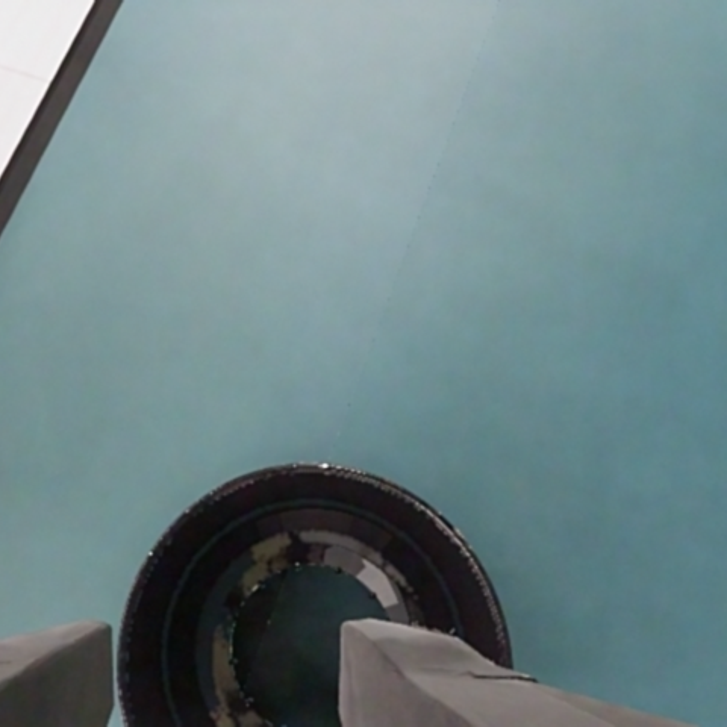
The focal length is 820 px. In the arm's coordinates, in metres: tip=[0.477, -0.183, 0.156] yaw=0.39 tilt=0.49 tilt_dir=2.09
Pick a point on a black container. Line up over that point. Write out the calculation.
Black container: pixel (237, 544)
Going straight down, the gripper lands at: (271, 636)
Gap right in the image ≈ -0.006 m
Gap up in the image ≈ 0.022 m
Image right, in the arm's axes = (cos(yaw), sin(yaw)) = (cos(0.39), sin(0.39)) = (0.925, 0.380)
Image up, in the arm's axes = (-sin(yaw), cos(yaw)) = (-0.380, 0.925)
Move = gap right × image right + gap up × image up = -0.006 × (0.925, 0.380) + 0.022 × (-0.380, 0.925) = (-0.014, 0.018) m
Target = tip + move = (0.477, -0.183) + (-0.014, 0.018) = (0.463, -0.165) m
Distance to move = √((-0.014)² + 0.018²) = 0.023 m
Lined up before the move (within 0.02 m)? 0.023 ≥ 0.02, so no
